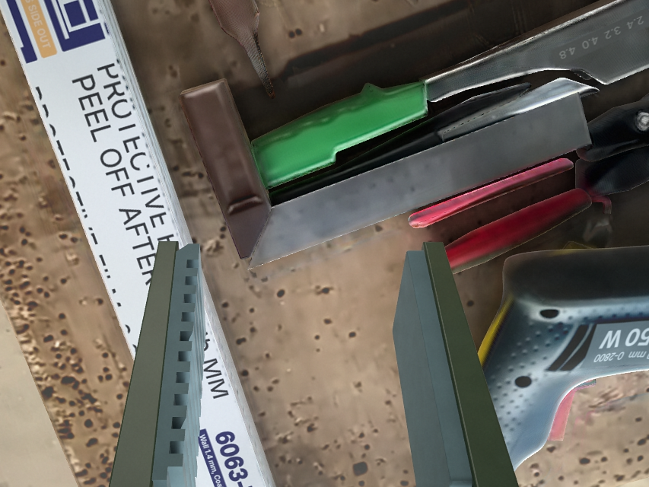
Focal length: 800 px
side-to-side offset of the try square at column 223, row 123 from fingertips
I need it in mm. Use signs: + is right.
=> -27
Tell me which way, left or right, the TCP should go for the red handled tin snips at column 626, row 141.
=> right
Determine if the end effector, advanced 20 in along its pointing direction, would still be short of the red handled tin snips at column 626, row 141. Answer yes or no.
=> No.
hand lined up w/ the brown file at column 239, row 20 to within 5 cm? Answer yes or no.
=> No.
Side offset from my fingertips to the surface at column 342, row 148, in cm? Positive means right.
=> +3.9
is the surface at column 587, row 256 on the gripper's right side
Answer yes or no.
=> Yes.
